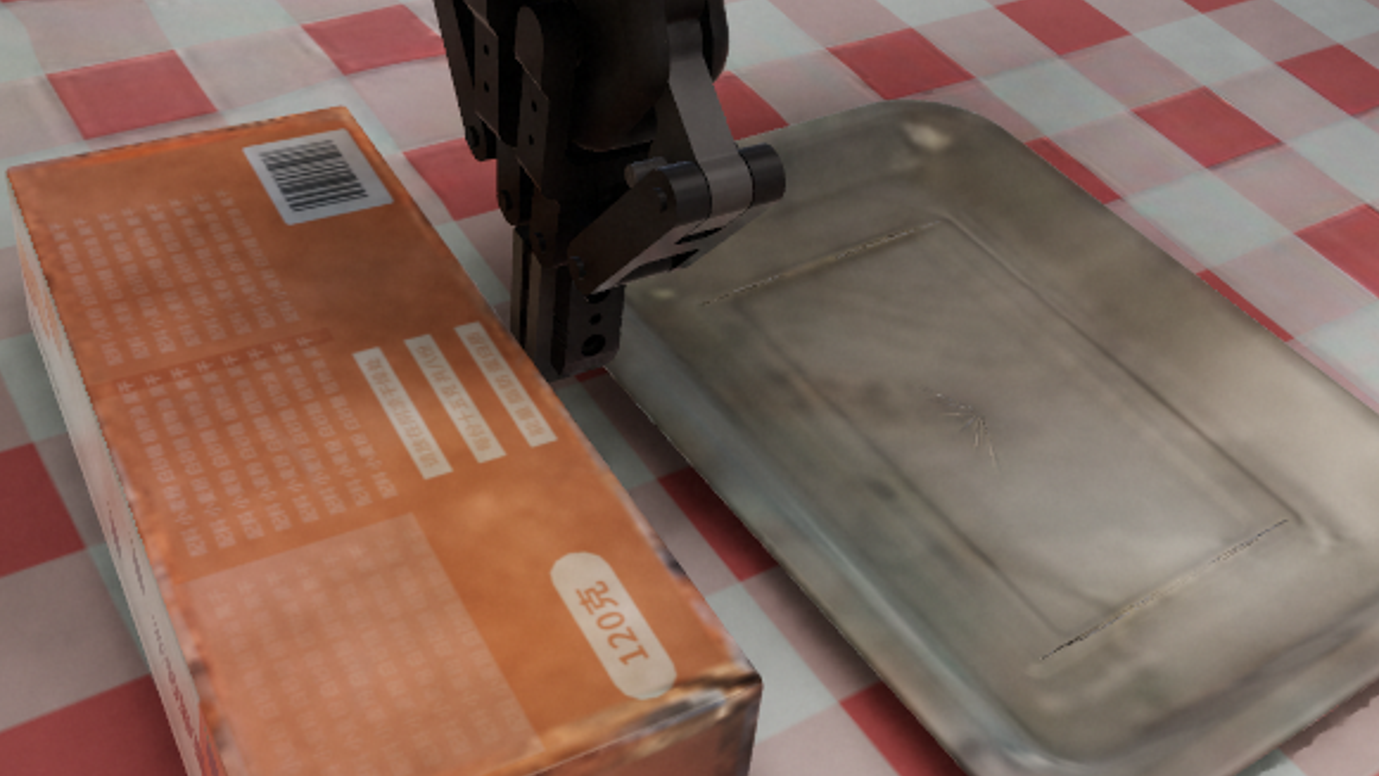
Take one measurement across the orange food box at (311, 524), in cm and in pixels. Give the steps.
Physical span: about 10.0 cm
Edge pixels: (123, 590), (581, 431)
Span in pixels = sqrt((581 - 123)^2 + (590 - 431)^2) = 485 px
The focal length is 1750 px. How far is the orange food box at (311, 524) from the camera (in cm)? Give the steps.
Distance = focal length * physical span / span in pixels = 1750 * 10.0 / 485 = 36.1 cm
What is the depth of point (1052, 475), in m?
0.473
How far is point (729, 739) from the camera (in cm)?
34.6
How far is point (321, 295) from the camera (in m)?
0.414
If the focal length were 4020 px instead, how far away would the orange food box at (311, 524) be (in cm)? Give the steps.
Distance = focal length * physical span / span in pixels = 4020 * 10.0 / 485 = 82.9 cm
